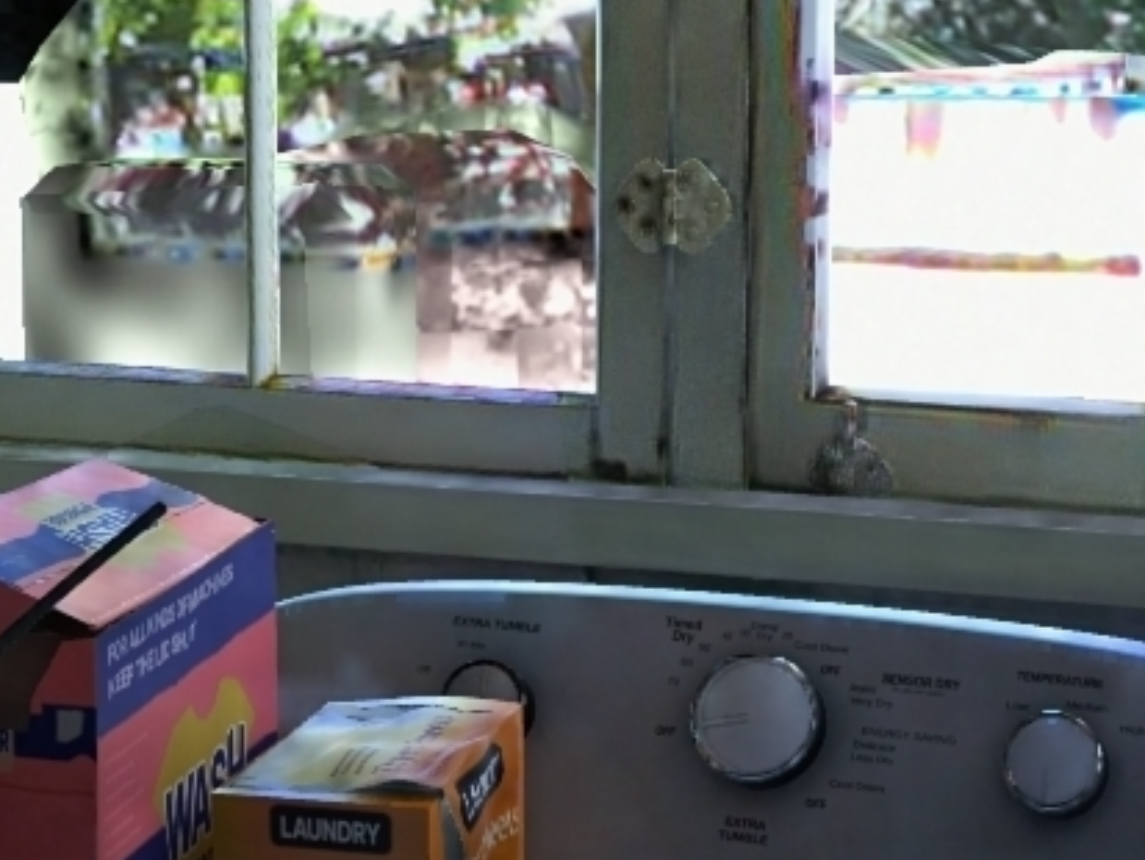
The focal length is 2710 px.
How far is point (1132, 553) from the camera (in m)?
1.583
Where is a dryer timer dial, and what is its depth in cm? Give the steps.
Location: (738, 719)
Endpoints: (709, 672), (806, 769)
Size in the image = sqrt((806 - 709)^2 + (769 - 672)^2) = 137 px
Actual size: about 7.0 cm
Depth = focal length * actual size / size in the image = 2710 * 7.0 / 137 = 138.5 cm
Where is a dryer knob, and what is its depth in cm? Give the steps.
Location: (1065, 789)
Endpoints: (1015, 727), (1094, 807)
Size in the image = sqrt((1094 - 1015)^2 + (807 - 727)^2) = 112 px
Actual size: about 5.4 cm
Depth = focal length * actual size / size in the image = 2710 * 5.4 / 112 = 130.7 cm
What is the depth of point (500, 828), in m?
1.340
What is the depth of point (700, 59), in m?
1.680
